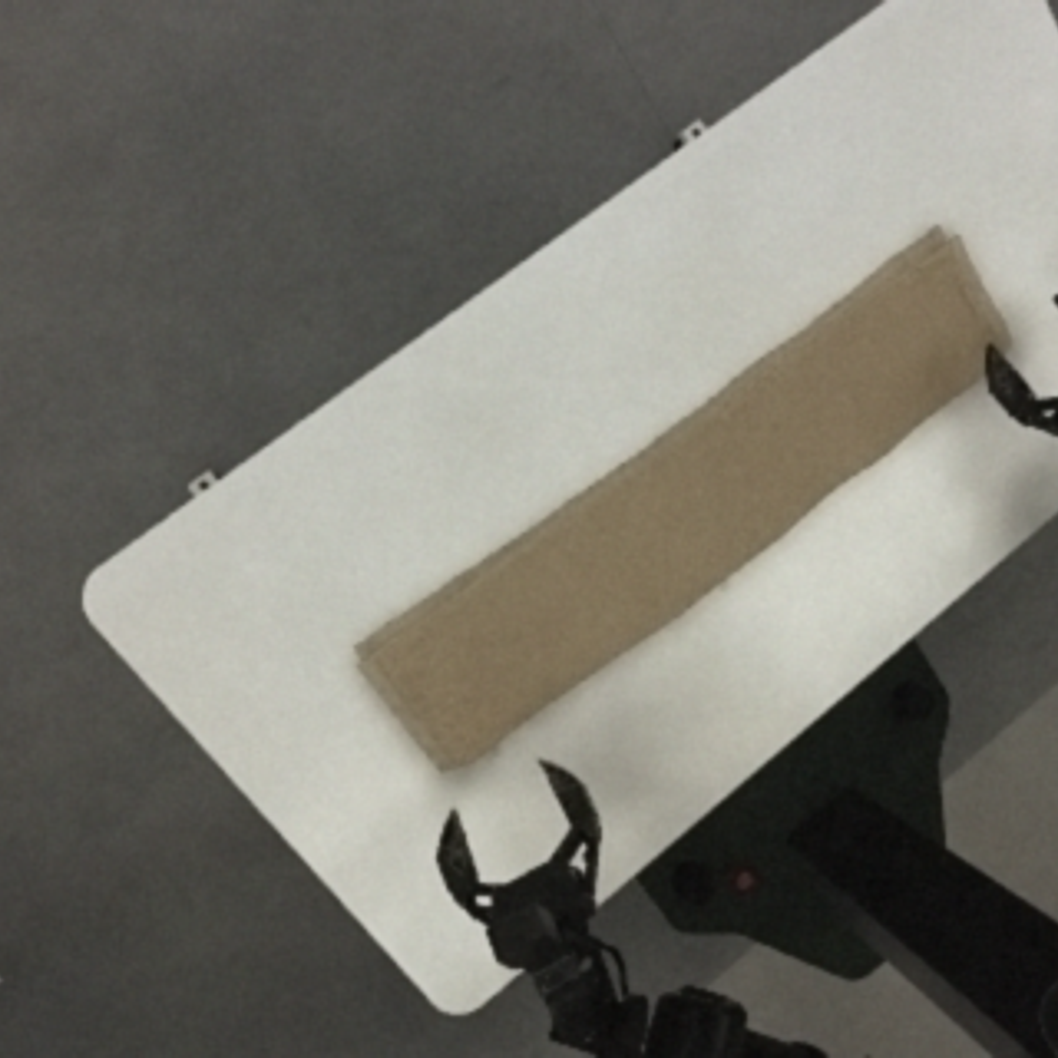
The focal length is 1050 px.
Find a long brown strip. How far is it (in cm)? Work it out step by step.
Location: (444, 679)
Endpoints: (396, 717), (986, 291)
Span in pixels = √((986 − 396)² + (717 − 291)²) = 728 px
Actual span ≈ 78.8 cm
Depth = focal length × actual span ÷ span in pixels = 1050 × 78.8 ÷ 728 = 113.7 cm
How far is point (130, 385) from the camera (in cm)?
167.2
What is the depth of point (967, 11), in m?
1.15
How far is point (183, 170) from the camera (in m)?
1.66
